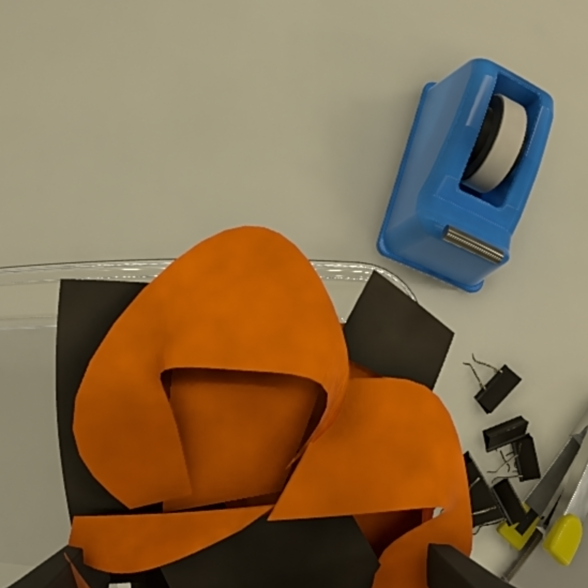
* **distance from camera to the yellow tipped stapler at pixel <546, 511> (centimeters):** 19.2
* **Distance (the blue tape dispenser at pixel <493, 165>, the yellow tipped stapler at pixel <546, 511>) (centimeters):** 15.8
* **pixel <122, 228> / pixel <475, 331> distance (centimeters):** 16.7
